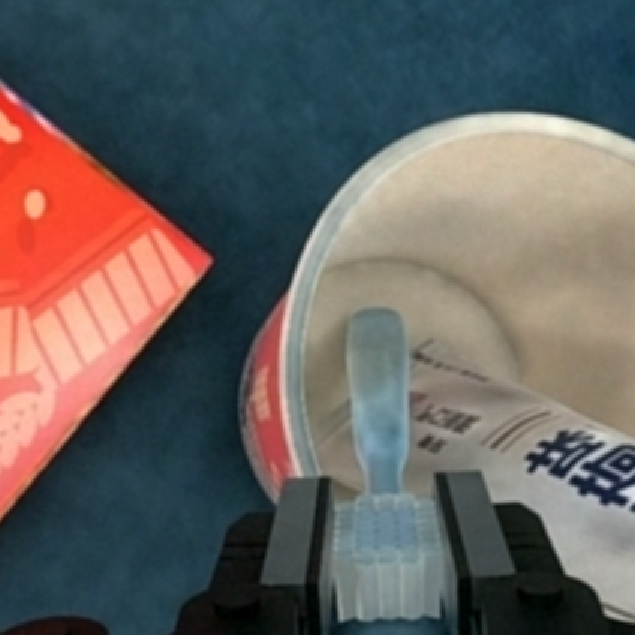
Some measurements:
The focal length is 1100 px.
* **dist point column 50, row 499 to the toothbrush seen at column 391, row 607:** 19.1 cm
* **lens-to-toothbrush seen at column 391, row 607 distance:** 13.0 cm
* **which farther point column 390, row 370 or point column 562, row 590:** point column 390, row 370
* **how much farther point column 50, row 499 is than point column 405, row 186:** 5.3 cm
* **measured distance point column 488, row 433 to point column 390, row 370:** 3.5 cm
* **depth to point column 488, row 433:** 25.4 cm
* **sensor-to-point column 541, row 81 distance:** 35.8 cm
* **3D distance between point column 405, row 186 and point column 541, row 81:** 13.0 cm
